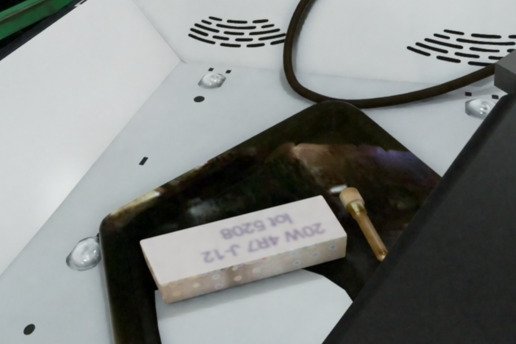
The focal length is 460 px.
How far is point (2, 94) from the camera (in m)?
0.271
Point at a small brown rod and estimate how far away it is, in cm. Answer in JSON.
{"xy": [357, 210], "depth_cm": 18.9}
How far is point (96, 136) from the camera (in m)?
0.267
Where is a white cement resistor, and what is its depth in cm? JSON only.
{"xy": [264, 250], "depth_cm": 17.2}
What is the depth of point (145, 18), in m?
0.359
